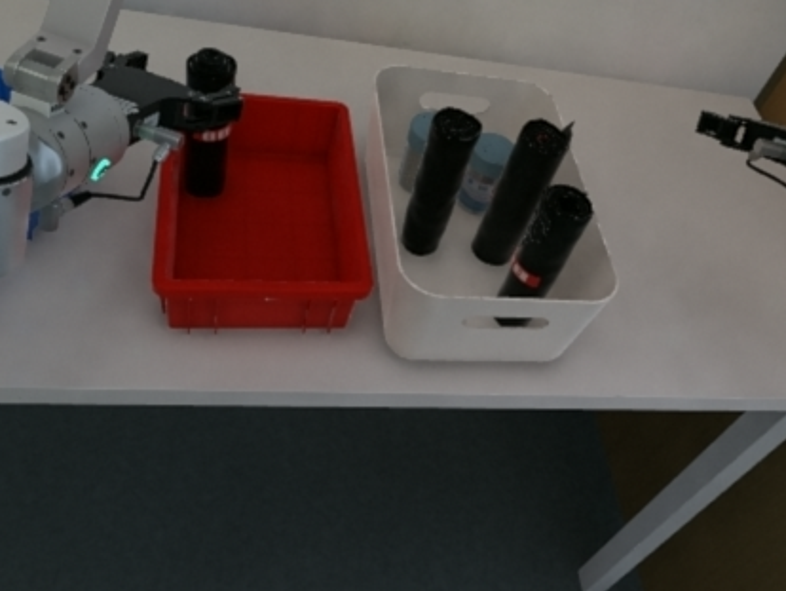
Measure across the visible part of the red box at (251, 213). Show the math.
Real size ≈ 17.5 cm
Opposite edges: (155, 213), (364, 213)
Size in pixels = 364 - 155 = 209 px
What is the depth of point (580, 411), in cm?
162.5
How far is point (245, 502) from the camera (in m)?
1.324
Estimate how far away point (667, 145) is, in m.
1.032
